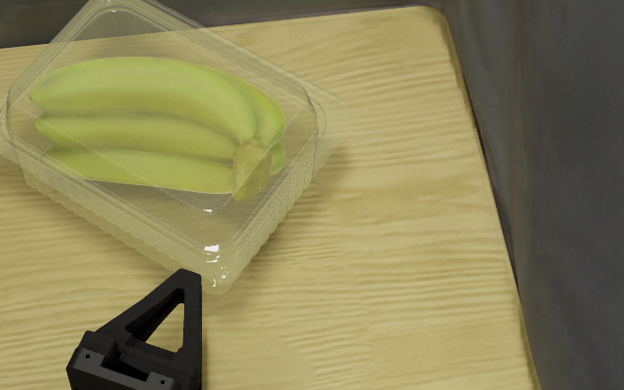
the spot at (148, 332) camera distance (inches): 32.1
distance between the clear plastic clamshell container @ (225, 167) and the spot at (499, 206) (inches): 8.6
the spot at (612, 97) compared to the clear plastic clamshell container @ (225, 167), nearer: spot at (612, 97)
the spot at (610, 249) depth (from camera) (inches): 24.3
